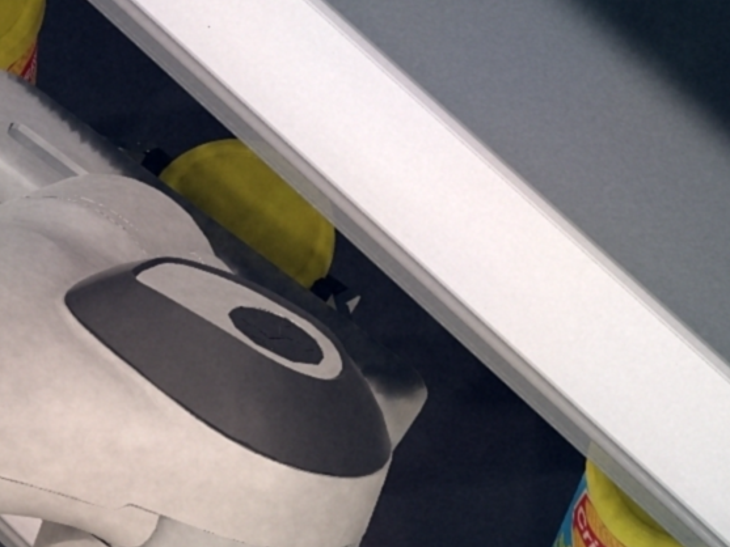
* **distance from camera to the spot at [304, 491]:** 43.5 inches
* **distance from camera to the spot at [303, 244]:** 53.3 inches
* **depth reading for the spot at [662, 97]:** 42.5 inches
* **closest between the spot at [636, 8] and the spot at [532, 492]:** The spot at [636, 8]
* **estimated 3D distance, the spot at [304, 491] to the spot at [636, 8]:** 6.9 inches
